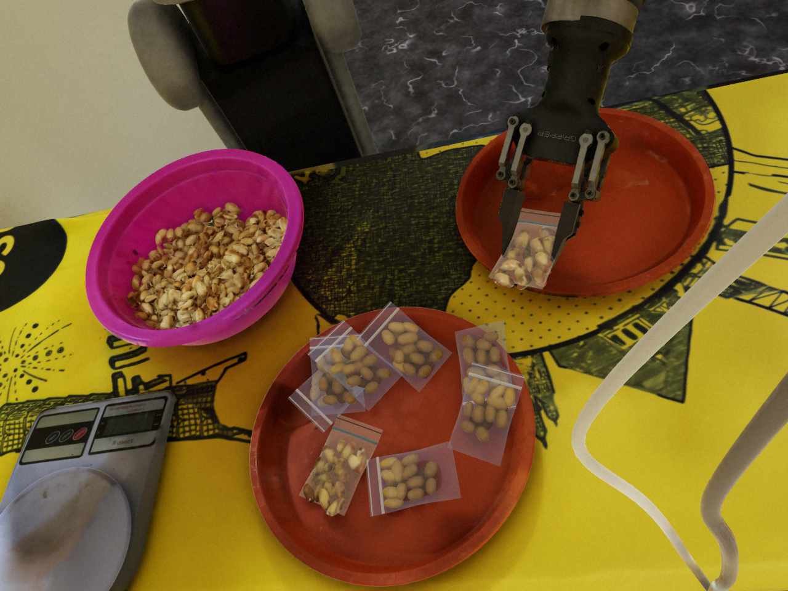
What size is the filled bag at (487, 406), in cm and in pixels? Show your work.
True span ≈ 7.8 cm
Endpoints: (473, 457), (498, 368)
Apparent span = √((498 - 473)² + (457 - 368)²) = 92 px
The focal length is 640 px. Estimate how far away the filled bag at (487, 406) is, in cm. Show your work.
Distance from the camera = focal length × true span / apparent span = 640 × 7.8 / 92 = 54.3 cm
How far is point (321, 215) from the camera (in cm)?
75.9
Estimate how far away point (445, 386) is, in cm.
59.2
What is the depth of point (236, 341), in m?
0.684
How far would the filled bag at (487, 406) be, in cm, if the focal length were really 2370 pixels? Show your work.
Distance from the camera = focal length × true span / apparent span = 2370 × 7.8 / 92 = 200.9 cm
